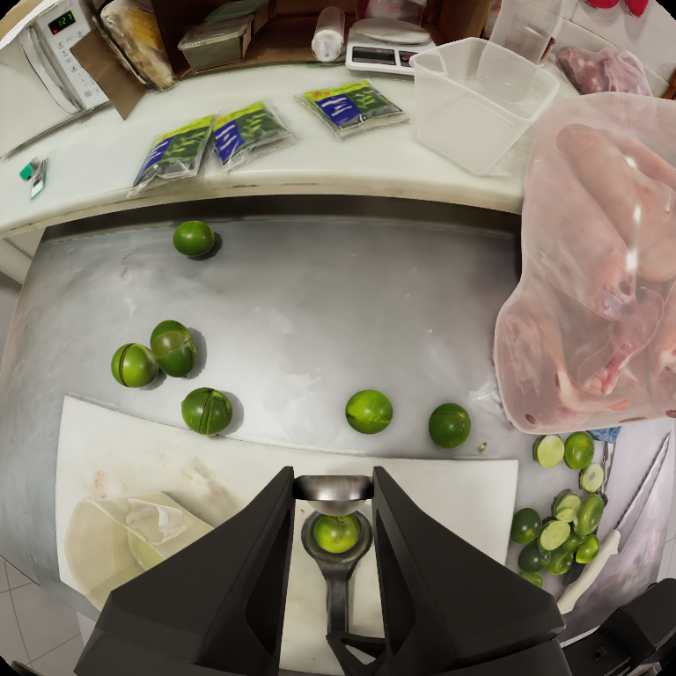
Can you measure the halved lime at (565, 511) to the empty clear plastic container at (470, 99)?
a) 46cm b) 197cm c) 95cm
a

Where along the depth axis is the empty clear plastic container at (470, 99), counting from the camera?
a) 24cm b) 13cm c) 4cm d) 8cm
a

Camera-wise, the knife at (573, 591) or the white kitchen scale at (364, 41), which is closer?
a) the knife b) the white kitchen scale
a

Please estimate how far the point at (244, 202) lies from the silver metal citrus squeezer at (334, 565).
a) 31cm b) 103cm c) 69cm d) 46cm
d

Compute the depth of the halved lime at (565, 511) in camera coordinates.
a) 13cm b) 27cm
b

